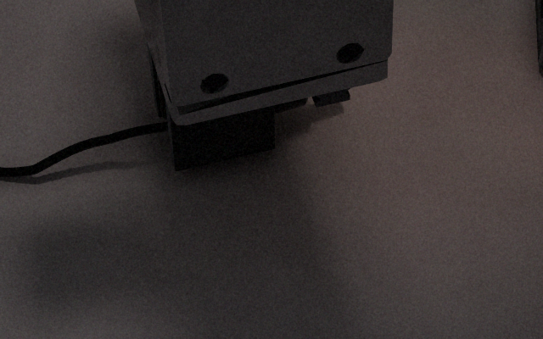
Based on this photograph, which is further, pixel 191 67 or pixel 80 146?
pixel 80 146

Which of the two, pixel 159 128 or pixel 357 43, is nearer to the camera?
pixel 357 43

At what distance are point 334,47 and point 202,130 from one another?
0.110 metres

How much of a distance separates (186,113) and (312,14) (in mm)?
32

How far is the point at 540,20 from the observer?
0.488m

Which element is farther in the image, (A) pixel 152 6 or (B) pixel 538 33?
(B) pixel 538 33

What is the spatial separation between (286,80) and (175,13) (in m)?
0.032

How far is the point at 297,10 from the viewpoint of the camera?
0.341 meters

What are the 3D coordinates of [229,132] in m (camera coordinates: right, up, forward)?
(-0.010, 0.009, 0.461)

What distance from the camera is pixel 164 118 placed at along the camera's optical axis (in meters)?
0.477

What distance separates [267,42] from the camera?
0.345m

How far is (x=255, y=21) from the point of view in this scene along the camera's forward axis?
340mm

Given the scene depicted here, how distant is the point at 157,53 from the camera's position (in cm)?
35.6

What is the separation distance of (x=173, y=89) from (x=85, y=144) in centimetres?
12.3

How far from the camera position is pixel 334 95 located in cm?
36.5

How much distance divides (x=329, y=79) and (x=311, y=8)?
21mm

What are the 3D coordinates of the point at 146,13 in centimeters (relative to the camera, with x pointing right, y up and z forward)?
(-2.4, 3.0, 35.9)

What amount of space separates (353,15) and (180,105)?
3.7cm

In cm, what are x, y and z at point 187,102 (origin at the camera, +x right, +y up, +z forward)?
(-1.6, 1.3, 35.2)

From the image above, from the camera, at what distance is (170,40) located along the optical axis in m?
0.338

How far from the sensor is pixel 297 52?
0.350 meters
